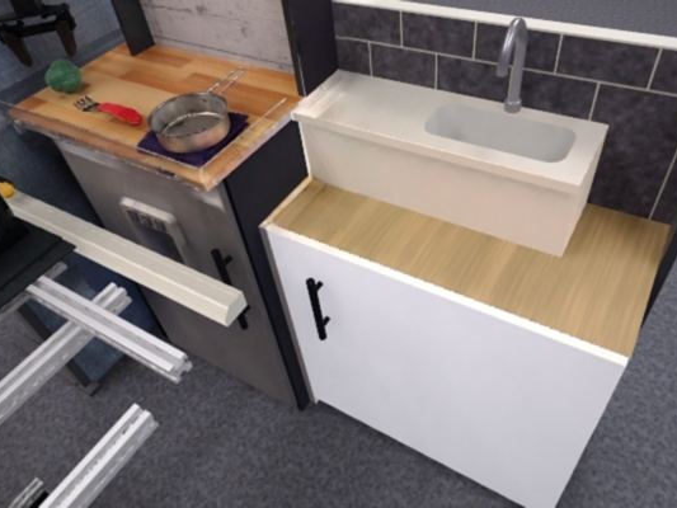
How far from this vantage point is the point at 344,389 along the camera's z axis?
0.942 m

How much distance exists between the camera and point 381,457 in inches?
38.56

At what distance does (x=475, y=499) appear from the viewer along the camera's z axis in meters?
0.910

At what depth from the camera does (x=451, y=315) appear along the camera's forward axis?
24.69 inches

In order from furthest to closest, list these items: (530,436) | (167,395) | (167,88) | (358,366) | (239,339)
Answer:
1. (167,395)
2. (239,339)
3. (358,366)
4. (167,88)
5. (530,436)

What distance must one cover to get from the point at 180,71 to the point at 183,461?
0.701 meters

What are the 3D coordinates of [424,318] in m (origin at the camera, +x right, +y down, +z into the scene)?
(0.107, 0.079, 0.661)

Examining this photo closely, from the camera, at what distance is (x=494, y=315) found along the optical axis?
23.07 inches

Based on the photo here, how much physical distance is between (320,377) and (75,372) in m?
0.521

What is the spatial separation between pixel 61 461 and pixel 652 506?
106.7 cm

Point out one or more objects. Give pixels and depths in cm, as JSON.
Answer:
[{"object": "cupboard door", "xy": [446, 374], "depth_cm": 72.1}, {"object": "fork", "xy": [123, 116], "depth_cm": 71.3}, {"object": "silver vessel", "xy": [191, 113], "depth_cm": 70.6}]

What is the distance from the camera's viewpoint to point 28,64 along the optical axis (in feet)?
2.475

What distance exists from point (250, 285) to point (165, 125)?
24.5 centimetres

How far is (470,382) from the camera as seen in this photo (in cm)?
70.3

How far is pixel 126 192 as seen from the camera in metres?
0.793

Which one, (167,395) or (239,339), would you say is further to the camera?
(167,395)

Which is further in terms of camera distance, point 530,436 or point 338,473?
point 338,473

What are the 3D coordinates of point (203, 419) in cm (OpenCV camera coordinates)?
(-26.8, 33.1, 107.4)
